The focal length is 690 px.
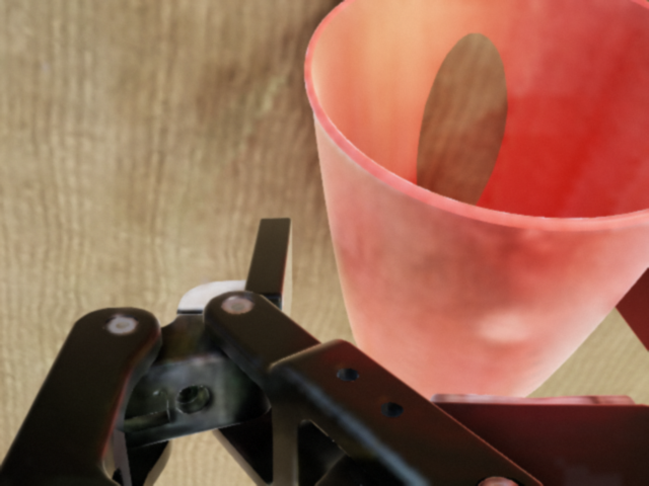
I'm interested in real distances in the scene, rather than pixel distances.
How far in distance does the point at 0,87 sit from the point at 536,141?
136mm

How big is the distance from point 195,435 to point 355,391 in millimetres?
180

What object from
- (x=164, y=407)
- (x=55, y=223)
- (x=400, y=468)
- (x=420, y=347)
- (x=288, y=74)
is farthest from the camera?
(x=55, y=223)

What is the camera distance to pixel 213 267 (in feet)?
0.674

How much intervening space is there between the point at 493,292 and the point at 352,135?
0.196ft

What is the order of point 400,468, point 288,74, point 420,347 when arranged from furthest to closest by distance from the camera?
1. point 288,74
2. point 420,347
3. point 400,468

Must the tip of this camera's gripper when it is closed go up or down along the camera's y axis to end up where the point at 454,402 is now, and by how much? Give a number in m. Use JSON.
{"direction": "down", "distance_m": 0.024}

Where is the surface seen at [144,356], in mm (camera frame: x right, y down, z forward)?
(-28, 18, 106)

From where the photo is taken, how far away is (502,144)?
17.9 centimetres

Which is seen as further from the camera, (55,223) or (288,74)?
(55,223)

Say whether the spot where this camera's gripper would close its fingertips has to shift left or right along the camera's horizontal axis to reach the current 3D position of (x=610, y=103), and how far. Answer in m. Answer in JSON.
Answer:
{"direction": "right", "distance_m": 0.034}

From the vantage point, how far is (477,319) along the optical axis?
0.126 metres

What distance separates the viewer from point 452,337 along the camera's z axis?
134 mm

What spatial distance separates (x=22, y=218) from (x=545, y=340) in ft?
0.477

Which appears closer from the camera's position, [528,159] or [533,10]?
[533,10]

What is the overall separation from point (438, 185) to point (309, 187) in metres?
0.035

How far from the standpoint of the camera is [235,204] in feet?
0.630

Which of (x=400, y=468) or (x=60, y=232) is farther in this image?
(x=60, y=232)

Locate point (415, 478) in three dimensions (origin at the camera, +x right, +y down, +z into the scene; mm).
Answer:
(10, 26, 77)

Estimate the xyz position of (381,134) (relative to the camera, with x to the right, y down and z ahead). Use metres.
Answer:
(0.014, -0.027, 0.171)

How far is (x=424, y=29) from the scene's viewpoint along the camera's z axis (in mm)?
158

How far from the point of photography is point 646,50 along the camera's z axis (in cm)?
14.4

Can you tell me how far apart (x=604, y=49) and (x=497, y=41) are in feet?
0.079

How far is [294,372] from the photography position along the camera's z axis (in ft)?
0.309

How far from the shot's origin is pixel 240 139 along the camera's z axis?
0.179 metres

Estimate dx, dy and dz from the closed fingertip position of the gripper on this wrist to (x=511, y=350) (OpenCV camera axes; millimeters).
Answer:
(6, 22, -37)

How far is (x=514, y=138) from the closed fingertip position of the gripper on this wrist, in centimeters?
3.2
